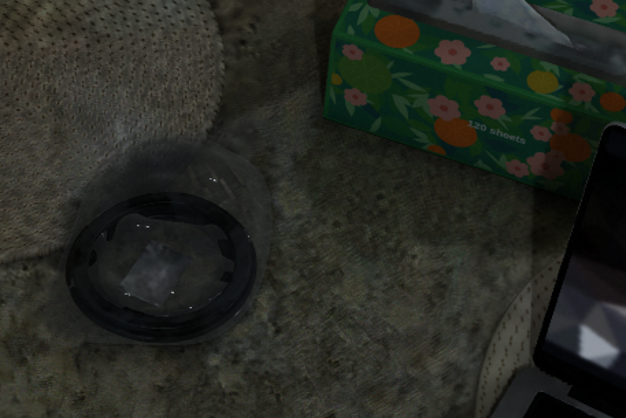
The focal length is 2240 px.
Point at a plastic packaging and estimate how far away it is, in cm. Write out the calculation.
Pixel: (193, 206)
Opposite edges: (76, 216), (260, 284)
Size in pixels = sqrt((260 - 76)^2 + (284 - 216)^2) = 196 px
Actual size: about 13.8 cm
Distance from the camera = focal length * actual size / size in pixels = 2240 * 13.8 / 196 = 157.7 cm
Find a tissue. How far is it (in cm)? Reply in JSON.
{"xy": [525, 18], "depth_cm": 155.9}
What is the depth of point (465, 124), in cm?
157.4
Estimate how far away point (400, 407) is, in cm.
147.4
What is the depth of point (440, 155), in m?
1.608
